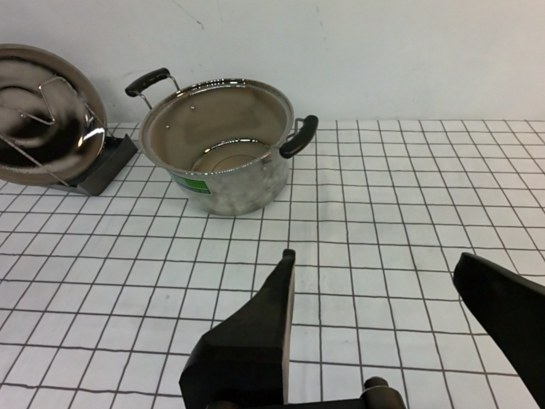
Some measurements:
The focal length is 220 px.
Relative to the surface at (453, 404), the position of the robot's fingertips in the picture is higher.
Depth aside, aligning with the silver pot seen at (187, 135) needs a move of 25.1 cm to the left and 4.3 cm up.
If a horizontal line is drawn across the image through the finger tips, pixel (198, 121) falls above it.
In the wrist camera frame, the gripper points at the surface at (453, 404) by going down.
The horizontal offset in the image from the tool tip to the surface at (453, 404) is 13.1 cm to the right.
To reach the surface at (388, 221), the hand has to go right.
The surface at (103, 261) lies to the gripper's left.
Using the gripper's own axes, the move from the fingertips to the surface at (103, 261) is 34.3 cm to the left, 13.3 cm down and 17.9 cm forward.
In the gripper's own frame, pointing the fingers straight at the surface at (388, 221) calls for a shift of 11.1 cm to the right and 8.7 cm down.
